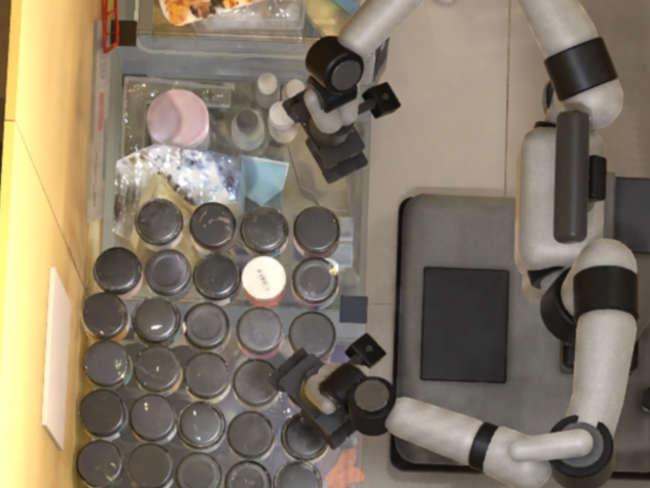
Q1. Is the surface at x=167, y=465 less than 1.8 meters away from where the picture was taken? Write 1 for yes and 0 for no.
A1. 0

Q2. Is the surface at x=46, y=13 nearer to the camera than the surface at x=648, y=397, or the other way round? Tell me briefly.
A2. That's the surface at x=46, y=13.

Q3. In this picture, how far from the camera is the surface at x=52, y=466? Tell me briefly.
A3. It's roughly 4.14 meters from the lens.

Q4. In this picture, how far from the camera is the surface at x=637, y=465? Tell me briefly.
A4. It's roughly 5.32 meters from the lens.

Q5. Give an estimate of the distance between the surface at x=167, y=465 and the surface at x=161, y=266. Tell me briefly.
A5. Somewhere around 0.29 meters.

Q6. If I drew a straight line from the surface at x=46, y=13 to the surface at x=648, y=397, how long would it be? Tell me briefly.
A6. ~1.82 meters

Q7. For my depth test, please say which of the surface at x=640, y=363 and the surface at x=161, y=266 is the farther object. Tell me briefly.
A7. The surface at x=640, y=363, I'd say.

